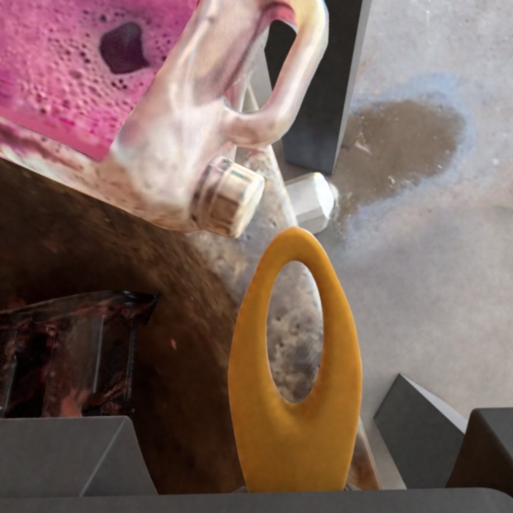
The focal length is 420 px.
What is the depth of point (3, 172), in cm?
40.7
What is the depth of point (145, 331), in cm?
57.8
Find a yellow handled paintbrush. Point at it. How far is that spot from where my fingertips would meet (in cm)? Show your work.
Where the fingertips would meet: pixel (293, 497), depth ≈ 14.3 cm
Yellow handled paintbrush: pixel (286, 438), depth ≈ 12.5 cm
Ahead = object depth - fingertip depth = 12.5 - 14.3 = -1.8 cm
Right of the fingertips ≈ -0.2 cm
Down from the fingertips ≈ -2.8 cm
Distance = √(ahead² + right² + down²) = √((-1.8)² + (-0.2)² + (-2.8)²) = 3.3 cm
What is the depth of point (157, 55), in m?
0.320
